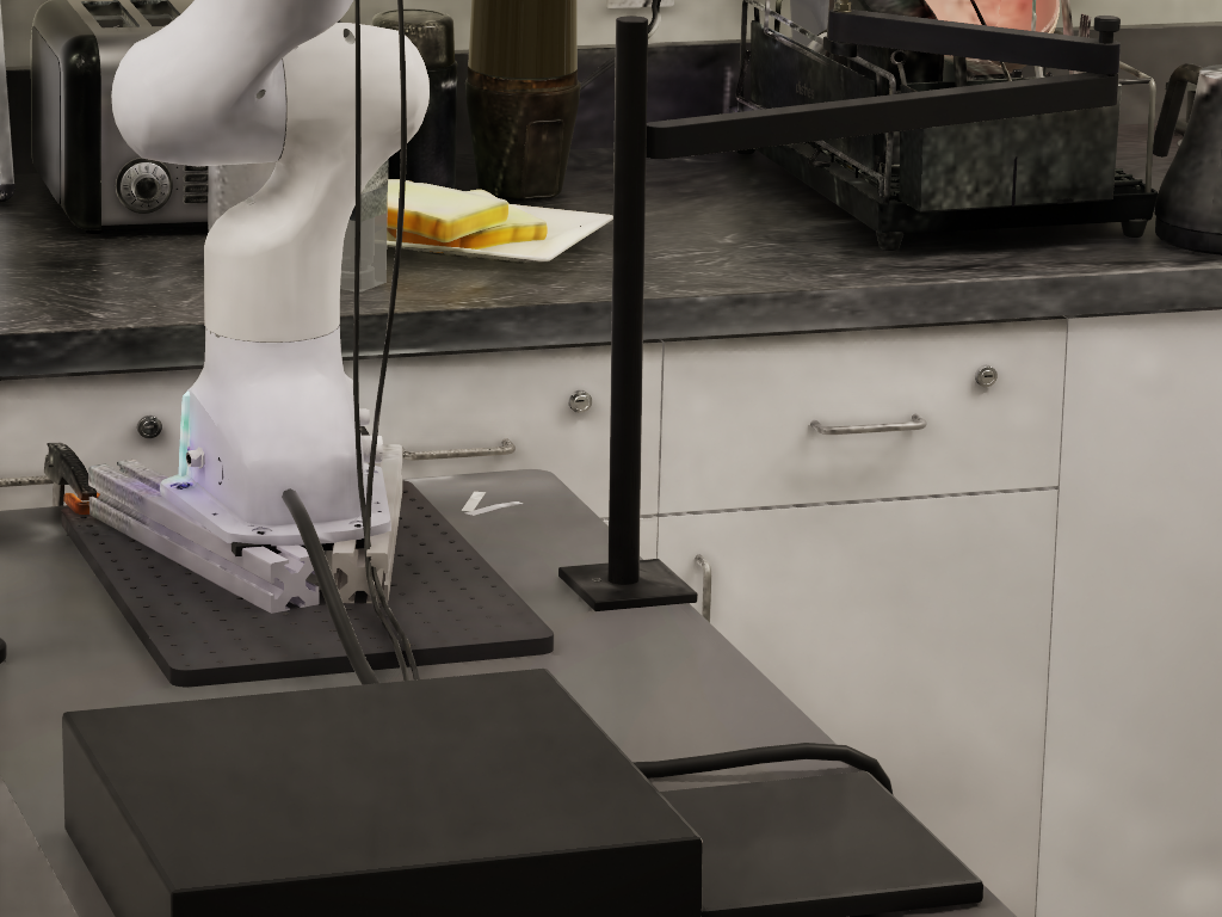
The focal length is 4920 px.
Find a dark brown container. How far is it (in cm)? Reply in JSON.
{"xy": [513, 133], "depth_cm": 476.9}
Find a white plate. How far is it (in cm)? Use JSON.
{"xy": [572, 225], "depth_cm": 466.2}
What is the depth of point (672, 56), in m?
5.030
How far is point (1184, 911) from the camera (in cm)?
481.6
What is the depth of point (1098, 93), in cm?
413.2
